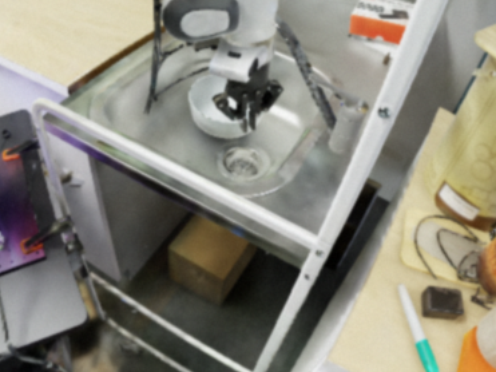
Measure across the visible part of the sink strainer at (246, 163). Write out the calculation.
Actual size ≈ 7.9 cm
Endpoints: (224, 163), (260, 163)
Size in pixels = 260 - 224 = 36 px
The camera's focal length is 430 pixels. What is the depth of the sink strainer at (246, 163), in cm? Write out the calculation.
Distance from the camera = focal length * actual size / size in pixels = 430 * 7.9 / 36 = 94.4 cm
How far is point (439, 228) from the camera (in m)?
0.641
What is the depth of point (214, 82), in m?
0.972
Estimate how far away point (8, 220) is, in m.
0.720
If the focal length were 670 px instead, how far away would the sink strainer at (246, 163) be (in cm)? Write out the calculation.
Distance from the camera = focal length * actual size / size in pixels = 670 * 7.9 / 36 = 147.0 cm
